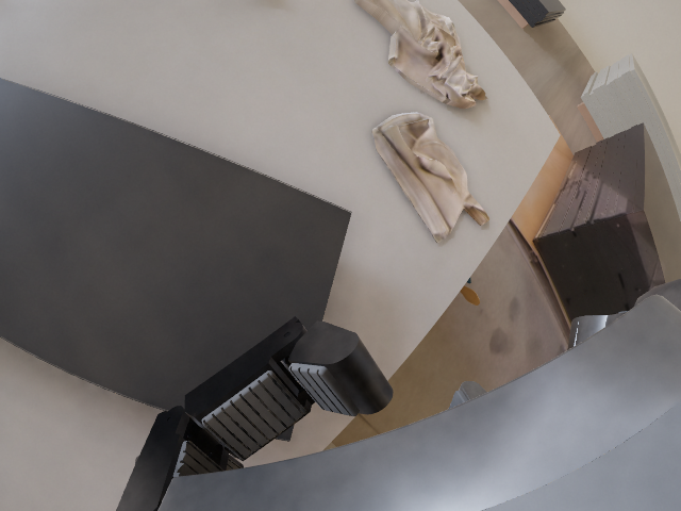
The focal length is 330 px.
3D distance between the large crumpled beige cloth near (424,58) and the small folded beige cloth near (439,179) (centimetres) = 18.7
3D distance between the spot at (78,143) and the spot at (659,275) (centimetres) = 189.8
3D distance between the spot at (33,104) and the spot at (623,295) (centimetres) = 204.5
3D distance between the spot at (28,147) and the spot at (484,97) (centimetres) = 56.9
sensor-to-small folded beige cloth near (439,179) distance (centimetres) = 36.4
